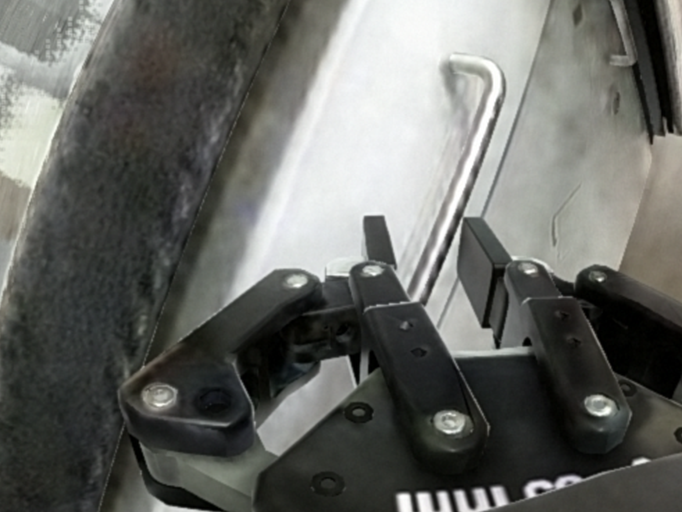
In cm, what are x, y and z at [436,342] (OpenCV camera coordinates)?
(1.7, 1.6, 9.0)

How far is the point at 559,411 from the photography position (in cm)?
7.7

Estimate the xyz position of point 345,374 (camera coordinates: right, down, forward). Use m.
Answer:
(0.002, 0.051, 0.210)

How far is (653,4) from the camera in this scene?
12.34 inches

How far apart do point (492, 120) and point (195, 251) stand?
108mm

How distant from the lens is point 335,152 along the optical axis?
0.524 feet

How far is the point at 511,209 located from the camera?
291 mm

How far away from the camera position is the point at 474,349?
323 mm

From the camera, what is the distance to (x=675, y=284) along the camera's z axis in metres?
0.70

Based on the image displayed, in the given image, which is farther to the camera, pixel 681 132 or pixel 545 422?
pixel 681 132

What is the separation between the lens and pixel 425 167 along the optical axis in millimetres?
199

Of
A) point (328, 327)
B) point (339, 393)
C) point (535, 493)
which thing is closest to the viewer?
point (535, 493)

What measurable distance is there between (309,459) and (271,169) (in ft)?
0.30

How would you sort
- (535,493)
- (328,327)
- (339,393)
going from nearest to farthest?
(535,493) → (328,327) → (339,393)

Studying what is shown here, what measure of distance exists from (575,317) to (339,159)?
3.71 inches

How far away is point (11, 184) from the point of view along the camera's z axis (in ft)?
0.30

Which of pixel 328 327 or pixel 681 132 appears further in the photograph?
pixel 681 132

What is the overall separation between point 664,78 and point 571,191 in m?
0.20

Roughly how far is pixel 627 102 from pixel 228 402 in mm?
514

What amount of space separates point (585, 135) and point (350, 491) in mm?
375

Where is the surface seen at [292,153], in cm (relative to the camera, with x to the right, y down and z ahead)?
(-1.5, -3.0, 14.7)

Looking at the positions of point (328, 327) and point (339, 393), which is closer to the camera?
point (328, 327)

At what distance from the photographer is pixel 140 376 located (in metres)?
0.08
